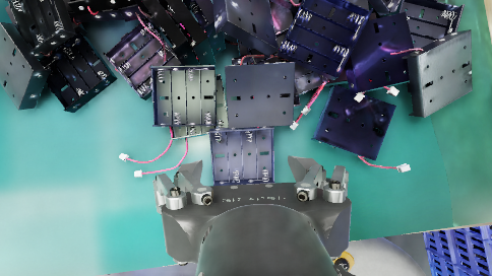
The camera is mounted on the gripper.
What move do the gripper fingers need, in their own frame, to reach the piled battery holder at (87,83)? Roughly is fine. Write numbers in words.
left: seventeen centimetres / up: seven centimetres / forward: five centimetres

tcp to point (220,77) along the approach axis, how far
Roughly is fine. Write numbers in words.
four centimetres

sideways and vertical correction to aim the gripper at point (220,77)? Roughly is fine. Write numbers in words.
left: three centimetres / up: eight centimetres

